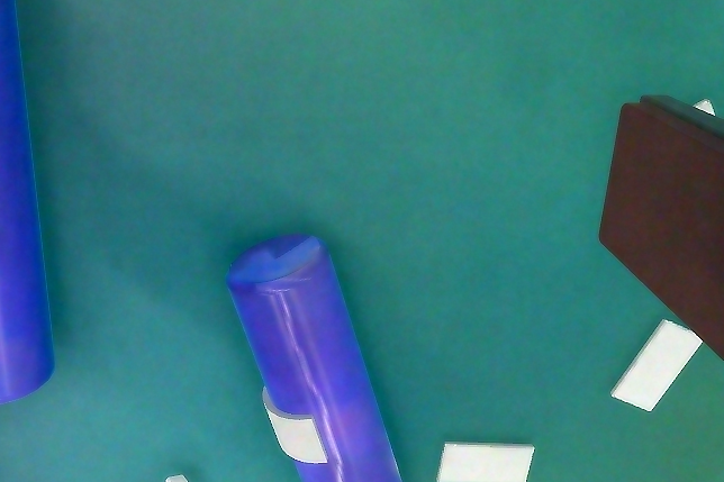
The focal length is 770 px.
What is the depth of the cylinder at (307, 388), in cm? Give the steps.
True span ~ 1.9 cm
Edge pixels: (264, 402), (366, 370)
Span in pixels = sqrt((366 - 264)**2 + (402 - 370)**2) = 107 px
Distance from the camera = focal length * true span / span in pixels = 770 * 1.9 / 107 = 13.7 cm
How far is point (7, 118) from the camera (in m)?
0.112
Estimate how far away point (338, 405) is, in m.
0.130
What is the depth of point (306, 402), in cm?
12.9
